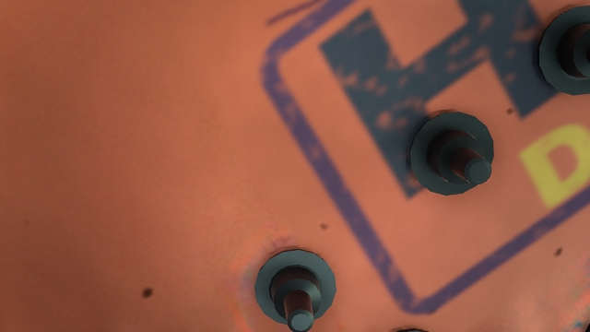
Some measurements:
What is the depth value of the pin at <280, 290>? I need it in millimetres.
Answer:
That's 92 millimetres.
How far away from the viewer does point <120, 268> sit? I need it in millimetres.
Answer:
The camera is 96 millimetres from point <120, 268>.
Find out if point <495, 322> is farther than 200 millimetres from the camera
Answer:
no
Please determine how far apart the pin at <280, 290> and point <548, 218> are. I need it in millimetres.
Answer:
Looks like 49 millimetres.
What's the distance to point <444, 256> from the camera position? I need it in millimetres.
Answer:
Looks like 99 millimetres.
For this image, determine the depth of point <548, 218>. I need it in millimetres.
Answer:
I'd estimate 99 millimetres.
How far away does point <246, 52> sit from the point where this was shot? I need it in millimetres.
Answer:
Maybe 88 millimetres.
